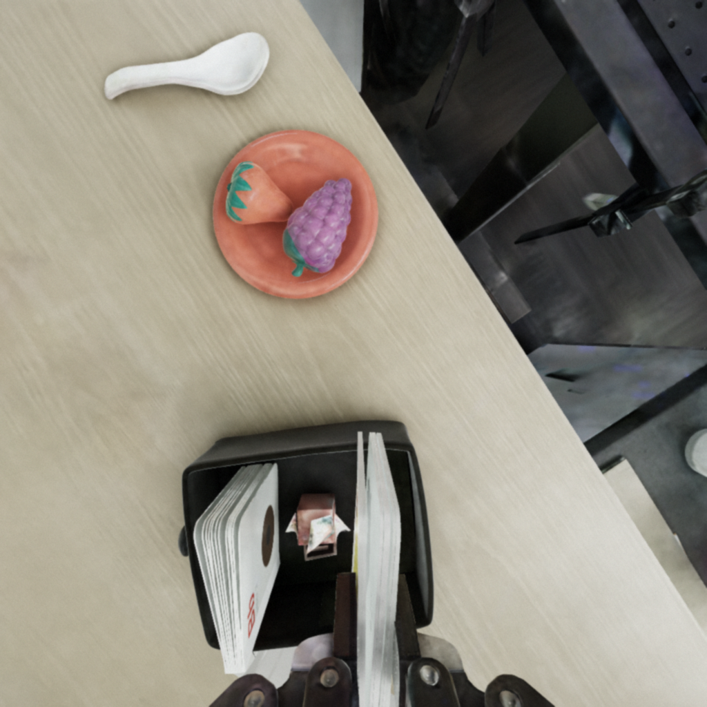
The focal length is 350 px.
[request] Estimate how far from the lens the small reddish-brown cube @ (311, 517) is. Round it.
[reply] The depth is 11 inches.
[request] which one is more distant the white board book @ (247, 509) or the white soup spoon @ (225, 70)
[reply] The white soup spoon is deeper.
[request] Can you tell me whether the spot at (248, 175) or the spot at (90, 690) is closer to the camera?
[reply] The spot at (248, 175), it seems.
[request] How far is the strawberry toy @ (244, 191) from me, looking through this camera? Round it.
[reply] 10 inches, roughly.
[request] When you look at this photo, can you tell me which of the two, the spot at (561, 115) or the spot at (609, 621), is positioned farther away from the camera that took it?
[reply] The spot at (561, 115), it's more distant.
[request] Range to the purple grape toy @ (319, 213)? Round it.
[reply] It's 10 inches away.
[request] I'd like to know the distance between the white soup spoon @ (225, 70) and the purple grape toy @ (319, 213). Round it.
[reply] That's roughly 6 inches.
